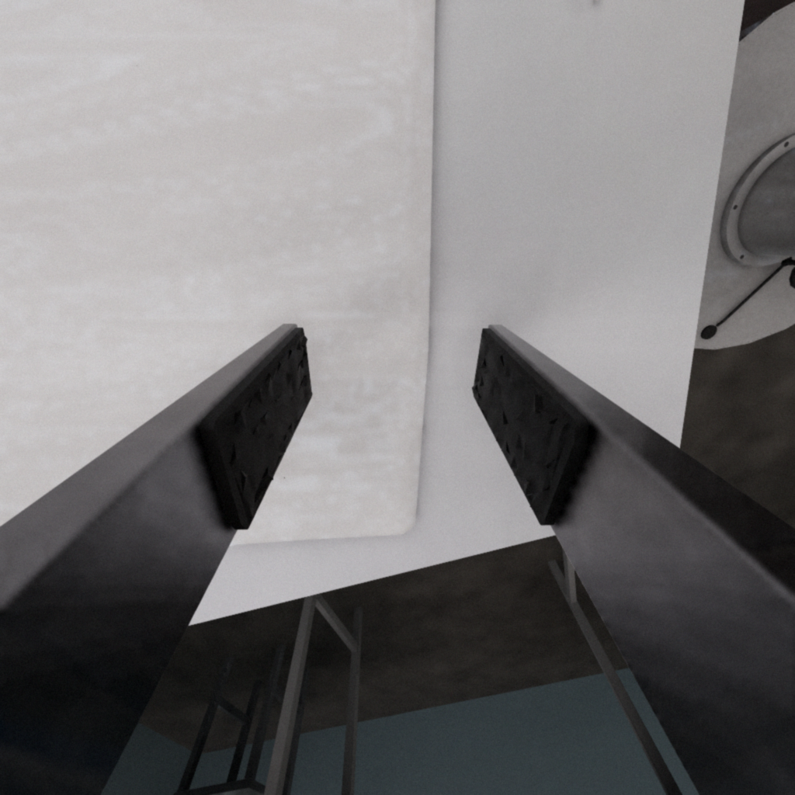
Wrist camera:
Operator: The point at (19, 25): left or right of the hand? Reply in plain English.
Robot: The lateral correction needed for the point at (19, 25) is to the left.
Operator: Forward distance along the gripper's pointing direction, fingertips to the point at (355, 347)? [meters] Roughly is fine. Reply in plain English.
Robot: The point at (355, 347) lies ahead of the gripper tips, along the gripper axis, by 0.03 m.
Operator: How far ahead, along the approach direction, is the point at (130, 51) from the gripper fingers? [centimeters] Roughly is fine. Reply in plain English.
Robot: In the pointing direction, the distance still to close between the jaws and the point at (130, 51) is 3 cm.
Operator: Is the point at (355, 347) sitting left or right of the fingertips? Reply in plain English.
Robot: Relative to the end effector, the point at (355, 347) falls on the left.
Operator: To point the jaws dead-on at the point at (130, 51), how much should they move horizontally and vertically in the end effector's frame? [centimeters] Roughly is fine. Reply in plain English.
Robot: To line the gripper up with the point at (130, 51) in its own frame, it should move 7 cm to the left and 8 cm up.
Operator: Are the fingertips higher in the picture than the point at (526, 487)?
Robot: Yes.
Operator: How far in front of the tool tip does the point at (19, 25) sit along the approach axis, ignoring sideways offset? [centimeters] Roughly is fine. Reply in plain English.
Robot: The forward distance from the fingertips along the gripper's axis to the point at (19, 25) is 3 cm.
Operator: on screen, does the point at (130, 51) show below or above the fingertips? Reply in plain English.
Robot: The point at (130, 51) appears above the fingertips in the picture.
